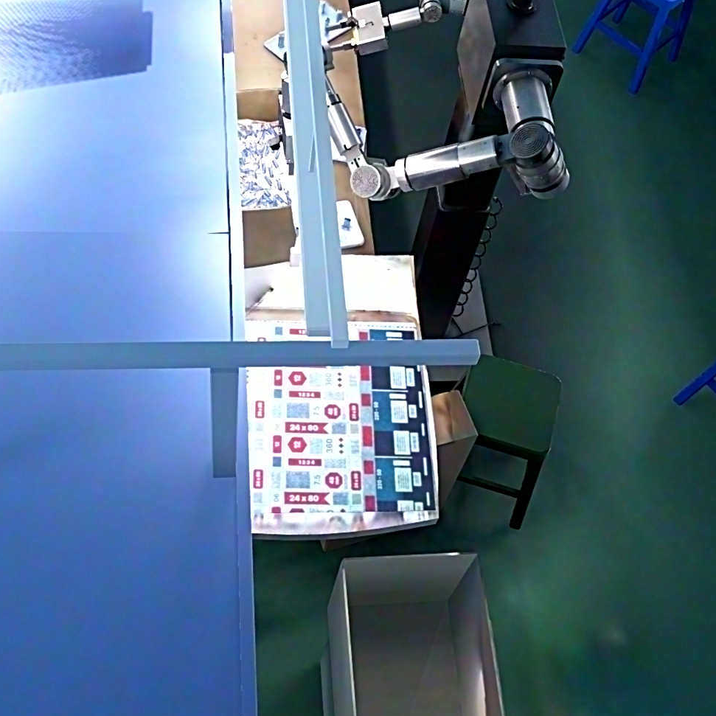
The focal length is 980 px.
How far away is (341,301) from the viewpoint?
1.47m

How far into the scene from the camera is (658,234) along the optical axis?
151.03 inches

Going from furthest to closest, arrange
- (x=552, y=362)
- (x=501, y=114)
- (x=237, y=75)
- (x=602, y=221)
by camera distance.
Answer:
1. (x=602, y=221)
2. (x=552, y=362)
3. (x=237, y=75)
4. (x=501, y=114)

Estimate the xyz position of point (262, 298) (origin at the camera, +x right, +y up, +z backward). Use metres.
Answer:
(-0.246, 0.153, -2.523)

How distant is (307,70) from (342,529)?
99.8cm

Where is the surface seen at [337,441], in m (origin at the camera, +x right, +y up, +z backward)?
(-0.049, -0.198, -2.330)

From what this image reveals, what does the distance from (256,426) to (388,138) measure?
1.94 meters

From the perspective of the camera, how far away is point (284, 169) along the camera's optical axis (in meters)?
2.60

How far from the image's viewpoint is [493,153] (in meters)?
2.12

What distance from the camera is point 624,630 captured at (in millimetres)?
2983

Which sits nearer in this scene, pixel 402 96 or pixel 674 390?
pixel 674 390

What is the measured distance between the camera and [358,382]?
2423 mm

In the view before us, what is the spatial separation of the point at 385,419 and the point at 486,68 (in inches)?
34.00

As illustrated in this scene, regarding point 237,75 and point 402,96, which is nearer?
point 237,75

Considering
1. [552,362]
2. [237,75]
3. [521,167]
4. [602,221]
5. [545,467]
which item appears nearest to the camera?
[521,167]

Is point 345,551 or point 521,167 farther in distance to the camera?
point 345,551

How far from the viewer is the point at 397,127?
3964mm

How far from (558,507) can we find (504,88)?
1475 millimetres

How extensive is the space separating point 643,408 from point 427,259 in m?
1.01

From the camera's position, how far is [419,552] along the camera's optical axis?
303.6cm

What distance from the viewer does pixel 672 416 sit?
11.173 ft

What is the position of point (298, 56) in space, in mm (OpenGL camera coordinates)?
(-121, 614, -2002)

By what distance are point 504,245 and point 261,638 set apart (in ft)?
5.69
